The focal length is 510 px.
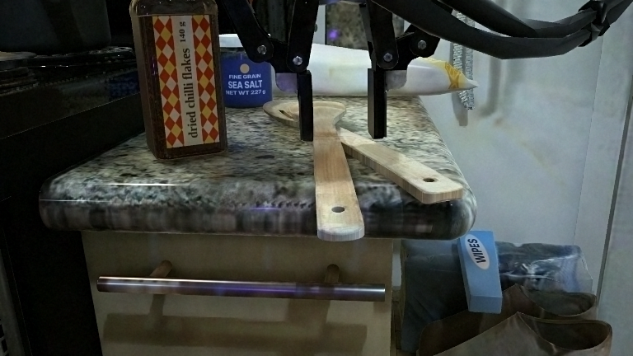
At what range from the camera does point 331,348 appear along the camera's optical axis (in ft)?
1.28

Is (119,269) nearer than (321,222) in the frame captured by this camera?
No

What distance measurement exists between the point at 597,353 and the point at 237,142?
1.603 feet

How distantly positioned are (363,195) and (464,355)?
16.03 inches

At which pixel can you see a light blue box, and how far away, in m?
[480, 275], 0.644 m

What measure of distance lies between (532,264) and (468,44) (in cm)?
70.6

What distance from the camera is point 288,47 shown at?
0.27 metres

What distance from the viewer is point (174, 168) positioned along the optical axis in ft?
1.20

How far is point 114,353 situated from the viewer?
1.359 feet

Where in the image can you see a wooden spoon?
(339, 222)

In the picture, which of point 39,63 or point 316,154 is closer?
point 316,154

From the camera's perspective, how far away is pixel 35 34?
1.819 feet

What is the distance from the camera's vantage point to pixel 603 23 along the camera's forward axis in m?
0.16

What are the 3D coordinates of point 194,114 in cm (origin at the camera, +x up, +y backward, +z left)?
(4.8, -37.9, 9.1)

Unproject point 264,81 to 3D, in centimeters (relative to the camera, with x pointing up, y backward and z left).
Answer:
(11.3, -59.1, 6.0)

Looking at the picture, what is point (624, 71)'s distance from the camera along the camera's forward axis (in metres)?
0.85

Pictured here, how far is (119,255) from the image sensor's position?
15.15 inches

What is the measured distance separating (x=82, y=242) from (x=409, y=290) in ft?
1.62

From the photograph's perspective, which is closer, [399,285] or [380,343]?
[380,343]
